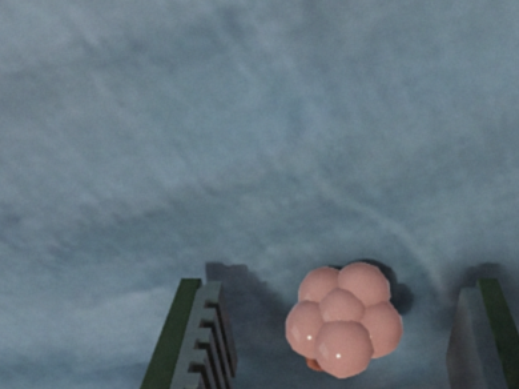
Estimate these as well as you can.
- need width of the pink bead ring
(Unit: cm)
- 1.9 cm
